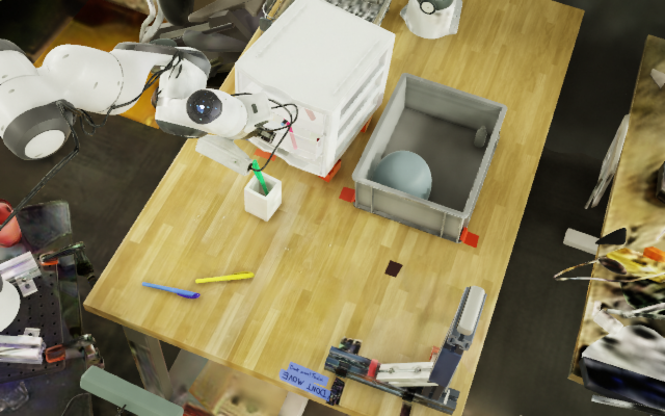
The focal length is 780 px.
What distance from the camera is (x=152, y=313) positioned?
1.816 meters

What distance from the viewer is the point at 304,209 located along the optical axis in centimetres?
200.5

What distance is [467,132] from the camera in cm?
217.7

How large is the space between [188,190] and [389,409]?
2.466 feet

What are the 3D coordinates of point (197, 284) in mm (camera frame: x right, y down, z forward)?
(-321, 182, 1866)

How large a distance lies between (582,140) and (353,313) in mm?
1600

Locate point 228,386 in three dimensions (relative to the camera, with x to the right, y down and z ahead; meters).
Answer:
(-0.297, 0.508, 2.229)

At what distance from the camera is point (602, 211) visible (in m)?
2.999

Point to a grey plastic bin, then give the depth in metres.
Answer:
(454, 122), 2.187 metres

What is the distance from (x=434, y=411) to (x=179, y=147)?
1.687m

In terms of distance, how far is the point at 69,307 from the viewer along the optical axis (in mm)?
1803

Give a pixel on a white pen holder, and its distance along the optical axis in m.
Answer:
(255, 188), 1.974 m

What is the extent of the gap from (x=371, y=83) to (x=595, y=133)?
54.62 inches

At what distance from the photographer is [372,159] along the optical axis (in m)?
2.018

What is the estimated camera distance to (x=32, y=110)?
1239 millimetres

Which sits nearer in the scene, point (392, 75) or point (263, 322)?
point (263, 322)

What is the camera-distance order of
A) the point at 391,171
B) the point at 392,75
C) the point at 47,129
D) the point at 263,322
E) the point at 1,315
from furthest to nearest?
the point at 392,75, the point at 391,171, the point at 263,322, the point at 1,315, the point at 47,129

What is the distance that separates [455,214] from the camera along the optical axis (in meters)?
1.878

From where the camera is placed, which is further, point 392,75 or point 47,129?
point 392,75
